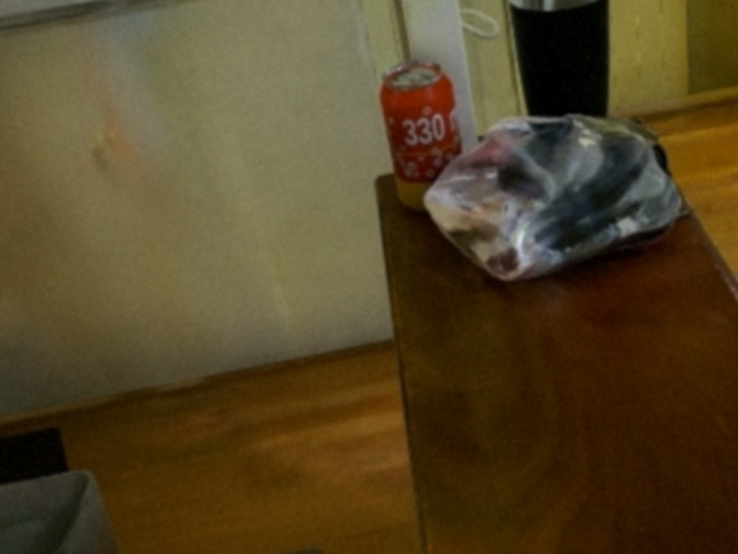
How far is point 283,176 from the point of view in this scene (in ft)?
7.313

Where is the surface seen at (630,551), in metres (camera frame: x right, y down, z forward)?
(0.151, 0.159, 0.578)

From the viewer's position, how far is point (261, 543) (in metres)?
2.063

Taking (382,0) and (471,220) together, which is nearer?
(471,220)

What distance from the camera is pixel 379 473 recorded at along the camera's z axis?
2151mm

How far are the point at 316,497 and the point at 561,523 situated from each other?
1.574 m

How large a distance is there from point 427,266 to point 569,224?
13.2 centimetres

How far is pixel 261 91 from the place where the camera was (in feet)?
6.954

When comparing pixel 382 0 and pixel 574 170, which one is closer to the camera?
pixel 574 170

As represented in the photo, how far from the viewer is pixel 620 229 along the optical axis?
2.580 ft

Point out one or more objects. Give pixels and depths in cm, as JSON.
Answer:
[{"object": "plastic bag", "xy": [534, 189], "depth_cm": 79.5}, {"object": "black tumbler", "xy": [554, 24], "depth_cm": 86.2}]

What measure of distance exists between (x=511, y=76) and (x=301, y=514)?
0.997 metres

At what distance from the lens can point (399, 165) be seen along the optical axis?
91.2 centimetres

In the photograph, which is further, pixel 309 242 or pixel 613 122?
pixel 309 242

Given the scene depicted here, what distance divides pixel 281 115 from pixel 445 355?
1464 millimetres

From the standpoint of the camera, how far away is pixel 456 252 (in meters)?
0.871

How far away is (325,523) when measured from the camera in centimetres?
206.9

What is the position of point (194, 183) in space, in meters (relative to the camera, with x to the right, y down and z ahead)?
(-0.365, -0.197, 2.230)
